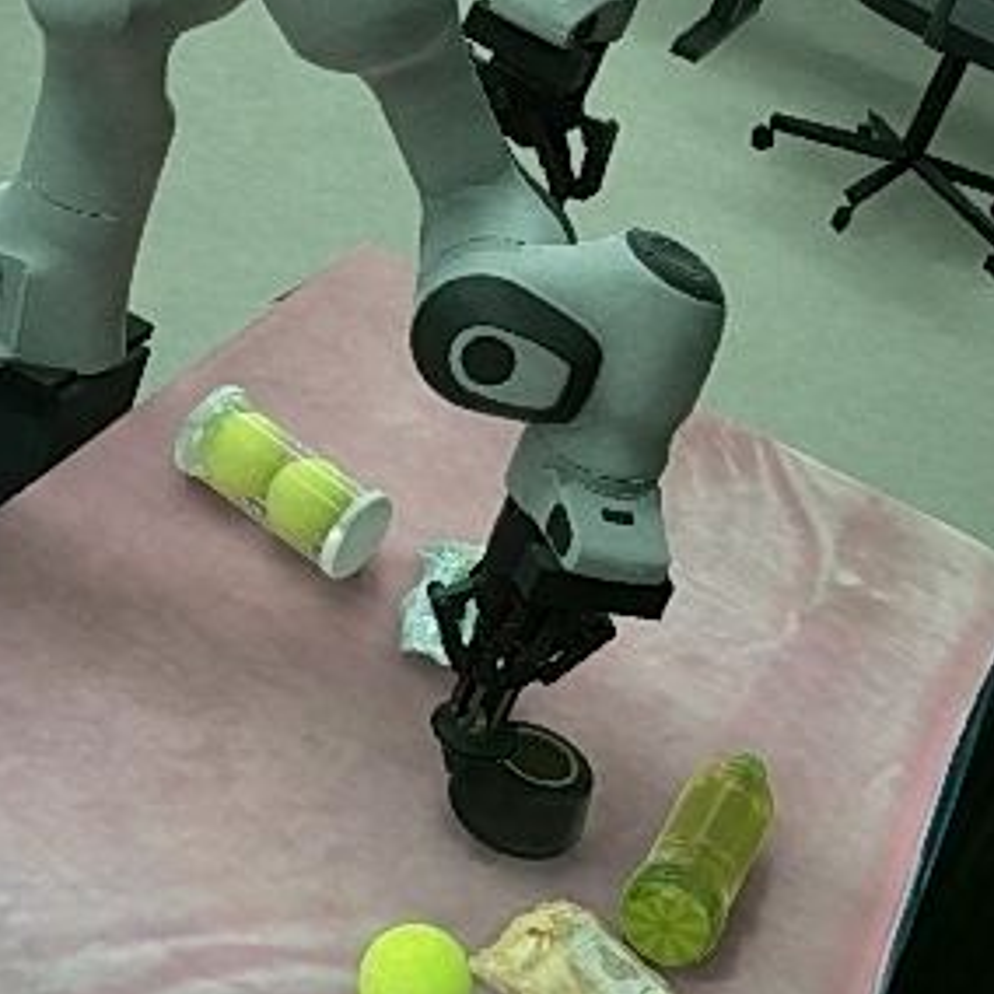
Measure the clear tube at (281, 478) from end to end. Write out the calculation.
True span ≈ 16.6 cm
Endpoints: (203, 420), (375, 549)
Span in pixels = sqrt((375 - 203)^2 + (549 - 420)^2) = 215 px
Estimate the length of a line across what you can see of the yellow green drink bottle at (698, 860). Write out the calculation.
True span ≈ 6.2 cm
Endpoints: (656, 840), (741, 882)
Span in pixels = sqrt((741 - 656)^2 + (882 - 840)^2) = 95 px
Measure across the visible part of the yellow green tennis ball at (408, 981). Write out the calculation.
True span ≈ 6.5 cm
Endpoints: (361, 981), (472, 981)
Span in pixels = 472 - 361 = 111 px
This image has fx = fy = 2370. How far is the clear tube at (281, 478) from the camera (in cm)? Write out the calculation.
Distance from the camera = focal length * true span / span in pixels = 2370 * 16.6 / 215 = 183.0 cm
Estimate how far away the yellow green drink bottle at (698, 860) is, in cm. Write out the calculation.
Distance from the camera = focal length * true span / span in pixels = 2370 * 6.2 / 95 = 154.7 cm
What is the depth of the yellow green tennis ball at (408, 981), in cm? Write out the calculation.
Distance from the camera = focal length * true span / span in pixels = 2370 * 6.5 / 111 = 138.8 cm
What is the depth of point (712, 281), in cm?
138.3
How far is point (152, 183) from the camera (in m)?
1.901
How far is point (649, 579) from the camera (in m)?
1.392
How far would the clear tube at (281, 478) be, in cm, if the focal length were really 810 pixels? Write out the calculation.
Distance from the camera = focal length * true span / span in pixels = 810 * 16.6 / 215 = 62.5 cm
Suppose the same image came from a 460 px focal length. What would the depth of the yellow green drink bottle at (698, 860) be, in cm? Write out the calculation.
Distance from the camera = focal length * true span / span in pixels = 460 * 6.2 / 95 = 30.0 cm
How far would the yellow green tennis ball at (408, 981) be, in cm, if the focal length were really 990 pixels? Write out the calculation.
Distance from the camera = focal length * true span / span in pixels = 990 * 6.5 / 111 = 58.0 cm
